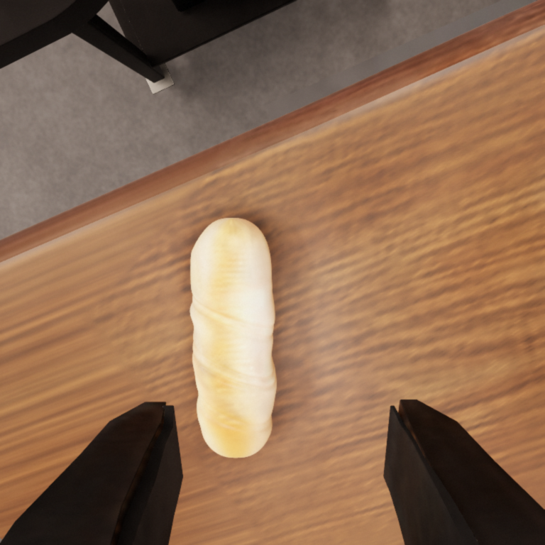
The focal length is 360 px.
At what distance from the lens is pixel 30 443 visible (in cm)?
17.1

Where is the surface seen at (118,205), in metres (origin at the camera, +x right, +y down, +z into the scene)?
(-0.059, -0.026, 0.137)

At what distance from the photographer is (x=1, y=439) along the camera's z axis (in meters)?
0.170

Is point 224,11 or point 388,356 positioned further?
point 224,11

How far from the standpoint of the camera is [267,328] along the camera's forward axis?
13.1cm

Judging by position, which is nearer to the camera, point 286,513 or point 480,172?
point 480,172

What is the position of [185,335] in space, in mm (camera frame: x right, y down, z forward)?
(-37, 27, 154)

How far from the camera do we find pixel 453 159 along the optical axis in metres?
0.133

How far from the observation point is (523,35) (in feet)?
0.395

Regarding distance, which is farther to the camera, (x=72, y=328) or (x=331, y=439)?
(x=331, y=439)

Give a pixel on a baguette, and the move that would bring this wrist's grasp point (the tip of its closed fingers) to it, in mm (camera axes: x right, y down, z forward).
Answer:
(224,409), offset (-21, 11, 49)

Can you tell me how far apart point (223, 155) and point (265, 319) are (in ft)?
0.204

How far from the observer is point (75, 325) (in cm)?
15.2

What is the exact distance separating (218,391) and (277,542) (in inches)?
4.77

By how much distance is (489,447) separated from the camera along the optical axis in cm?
17.6

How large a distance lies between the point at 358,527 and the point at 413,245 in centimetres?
15.5

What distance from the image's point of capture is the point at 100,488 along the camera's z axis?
61mm
